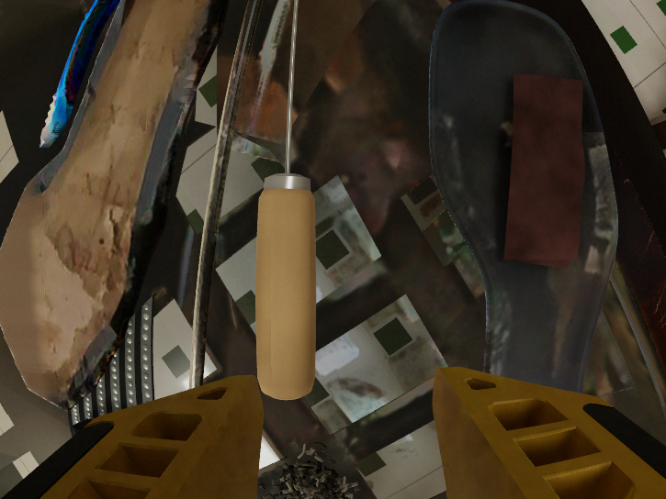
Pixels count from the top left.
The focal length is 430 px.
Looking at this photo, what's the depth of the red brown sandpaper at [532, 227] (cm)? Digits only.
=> 15.1
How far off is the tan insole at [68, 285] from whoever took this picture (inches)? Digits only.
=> 6.7
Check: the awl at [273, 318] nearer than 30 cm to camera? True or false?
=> True
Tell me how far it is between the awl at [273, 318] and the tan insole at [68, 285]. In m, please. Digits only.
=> 0.101
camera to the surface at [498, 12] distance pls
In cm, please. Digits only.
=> 13.8
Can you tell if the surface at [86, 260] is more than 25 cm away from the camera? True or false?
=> False
